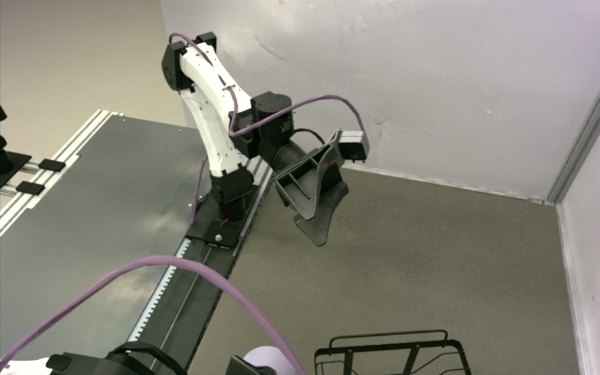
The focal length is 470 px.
whether the black dish rack seen at column 331, row 350 is farther from the viewer than the spot at column 259, row 190
(yes/no) No.
If I drew a straight line from the spot at column 539, row 342 to the black dish rack seen at column 331, row 350, how long would it be (cm)? Leave out the unit. 51.3
What's the depth of the spot at column 84, row 335 in this frame (cm)? Leave out the unit. 93.4
What's the length of the vector from the spot at column 35, row 221 to the spot at column 528, row 302 (cm)? Leave out the unit. 113.8
From this vantage point, how far off is the spot at column 170, row 82 (cm)? Leave out the unit. 96.3
From where the camera sits, does the spot at column 528, row 302 lie nearer than the spot at column 35, row 221? (yes/no) Yes.
From this vantage point, how far off is the spot at column 224, row 120 (cm)? Leave out the unit. 84.3
